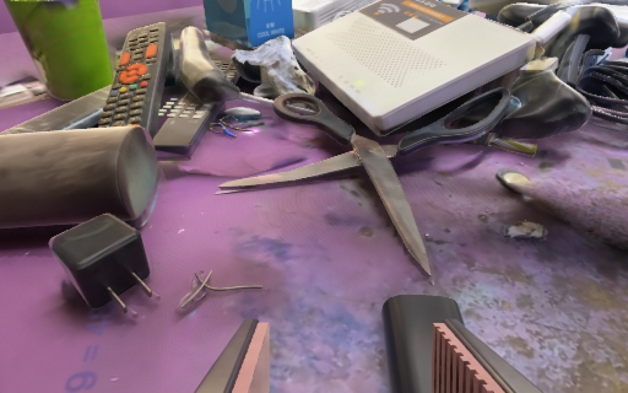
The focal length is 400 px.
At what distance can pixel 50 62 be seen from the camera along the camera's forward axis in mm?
358

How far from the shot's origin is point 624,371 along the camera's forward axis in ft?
0.567

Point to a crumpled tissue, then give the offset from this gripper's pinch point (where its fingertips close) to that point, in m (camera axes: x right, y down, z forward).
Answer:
[274,53], offset (-0.048, -0.180, 0.268)

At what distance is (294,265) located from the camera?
21.9cm

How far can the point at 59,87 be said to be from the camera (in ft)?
1.230

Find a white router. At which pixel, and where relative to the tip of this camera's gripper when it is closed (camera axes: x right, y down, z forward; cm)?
[399,86], offset (5.3, -12.5, 18.4)

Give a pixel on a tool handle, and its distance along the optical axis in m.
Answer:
(207,73), 0.341 m

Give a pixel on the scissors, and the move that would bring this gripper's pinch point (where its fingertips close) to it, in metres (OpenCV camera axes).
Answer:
(386,193), offset (0.038, -0.046, 0.149)

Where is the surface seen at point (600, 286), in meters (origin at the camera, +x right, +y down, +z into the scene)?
(0.151, 0.048, 0.211)

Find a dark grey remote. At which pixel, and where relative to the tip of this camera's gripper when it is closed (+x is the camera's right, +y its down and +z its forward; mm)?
(125, 107), offset (-162, -116, 211)

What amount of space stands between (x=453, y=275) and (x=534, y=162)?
0.501ft

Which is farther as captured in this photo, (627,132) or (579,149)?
(627,132)

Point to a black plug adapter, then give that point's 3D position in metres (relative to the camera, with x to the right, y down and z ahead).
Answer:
(97, 256), at (-0.098, 0.027, 0.180)

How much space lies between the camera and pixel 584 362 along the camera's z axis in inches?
6.92

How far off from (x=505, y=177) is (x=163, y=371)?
25.6cm

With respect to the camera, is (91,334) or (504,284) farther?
(504,284)

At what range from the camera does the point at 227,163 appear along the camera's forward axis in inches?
11.88

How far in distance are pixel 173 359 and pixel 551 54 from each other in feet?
1.148

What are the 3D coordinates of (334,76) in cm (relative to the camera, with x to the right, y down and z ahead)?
(1.7, -9.9, 32.9)

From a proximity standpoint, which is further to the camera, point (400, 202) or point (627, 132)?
point (627, 132)

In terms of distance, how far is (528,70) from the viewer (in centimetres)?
32.2

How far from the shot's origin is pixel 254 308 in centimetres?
19.6

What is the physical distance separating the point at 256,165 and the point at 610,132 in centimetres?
31.4
